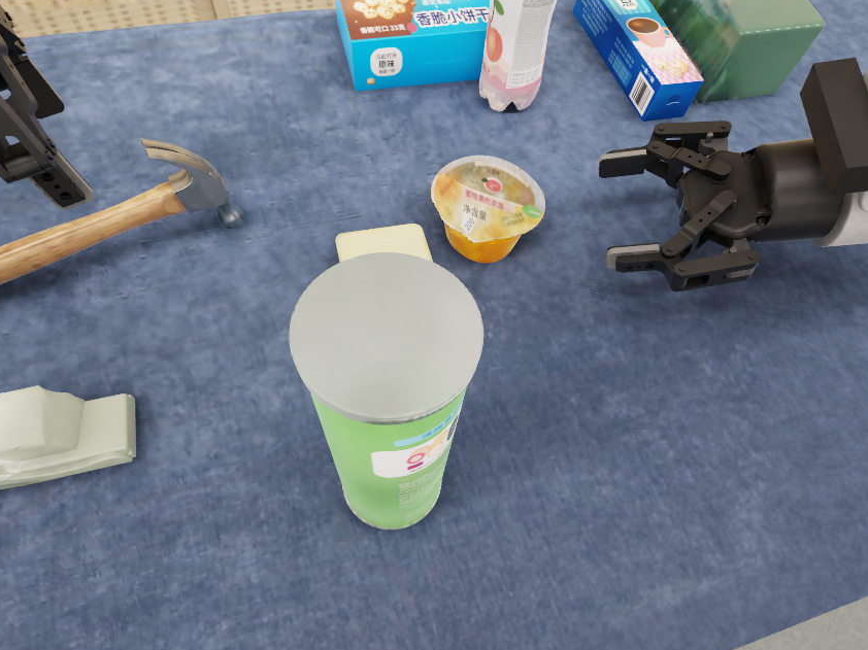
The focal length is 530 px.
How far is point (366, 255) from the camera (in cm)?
20.9
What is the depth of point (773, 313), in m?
0.47
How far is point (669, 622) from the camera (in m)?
0.35
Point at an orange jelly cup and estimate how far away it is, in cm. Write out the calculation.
Position in the image: (479, 187)
Endpoints: (445, 165), (519, 238)
Apparent span = sqrt((519 - 445)^2 + (238 - 165)^2) = 104 px
Actual span ≈ 9.5 cm
Depth = focal length * actual span / apparent span = 530 * 9.5 / 104 = 48.4 cm
